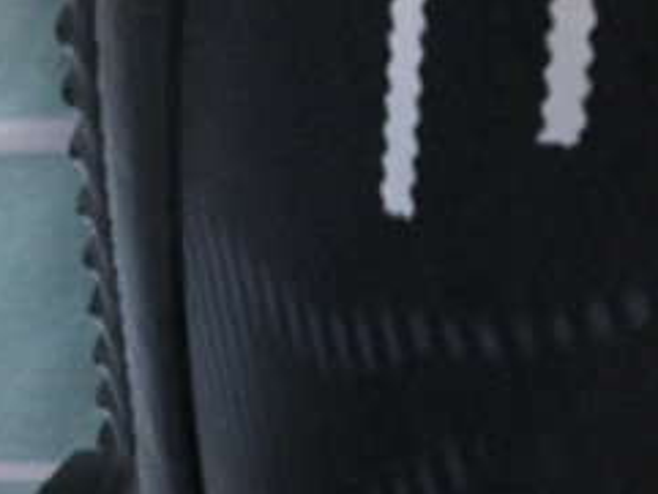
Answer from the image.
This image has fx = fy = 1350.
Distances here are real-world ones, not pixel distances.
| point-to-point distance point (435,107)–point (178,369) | 0.044 m |
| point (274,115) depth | 0.098 m |
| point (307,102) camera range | 0.095 m |
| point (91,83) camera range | 0.120 m |
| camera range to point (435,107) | 0.087 m |
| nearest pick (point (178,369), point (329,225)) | point (329,225) |
